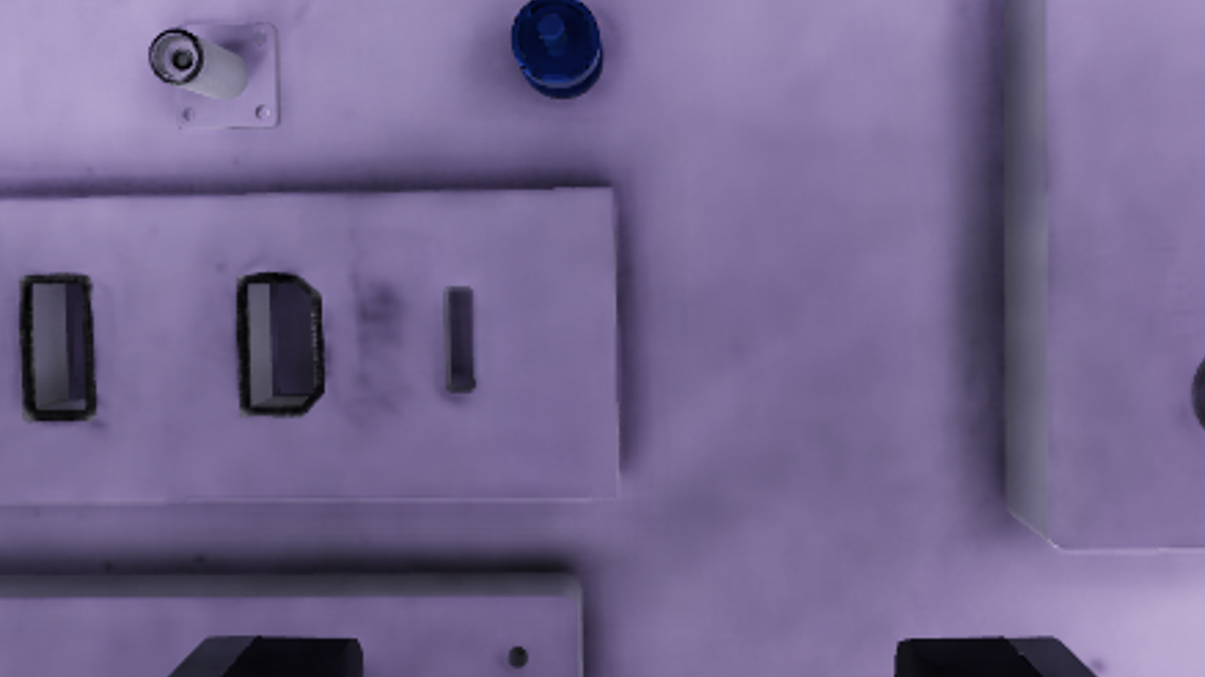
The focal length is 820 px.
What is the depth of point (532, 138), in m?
0.139
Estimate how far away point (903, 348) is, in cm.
13.8
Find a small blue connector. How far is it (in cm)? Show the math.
Position in the image: (548, 61)
Opposite edges: (512, 46), (601, 46)
Apparent span = 601 - 512 = 89 px
Physical span: about 1.3 cm
Depth = focal length * physical span / apparent span = 820 * 1.3 / 89 = 12.0 cm
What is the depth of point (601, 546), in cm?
14.1
